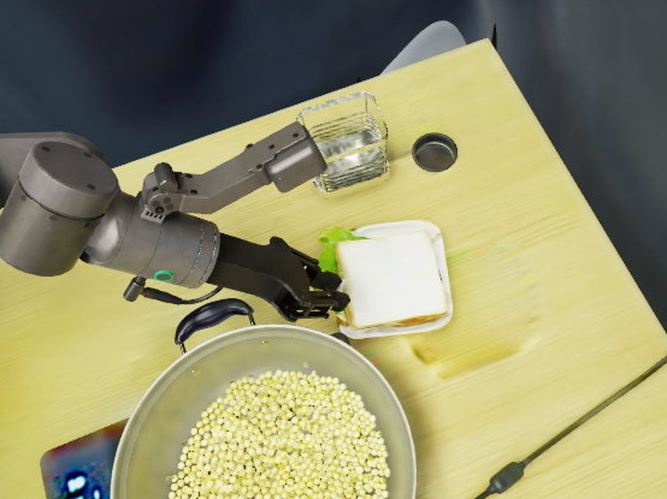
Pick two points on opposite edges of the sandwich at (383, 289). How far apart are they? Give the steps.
Physical span ≈ 10.9 cm
Edge pixels: (372, 238), (391, 326)
Apparent span = √((391 - 372)² + (326 - 238)²) = 90 px
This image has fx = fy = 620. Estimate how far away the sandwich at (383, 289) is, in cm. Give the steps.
Depth = focal length · physical span / apparent span = 620 · 10.9 / 90 = 75.1 cm
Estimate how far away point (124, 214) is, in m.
0.44
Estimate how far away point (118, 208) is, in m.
0.43
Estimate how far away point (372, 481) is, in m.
0.62
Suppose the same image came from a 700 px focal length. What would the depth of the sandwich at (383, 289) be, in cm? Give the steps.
Depth = focal length · physical span / apparent span = 700 · 10.9 / 90 = 84.8 cm
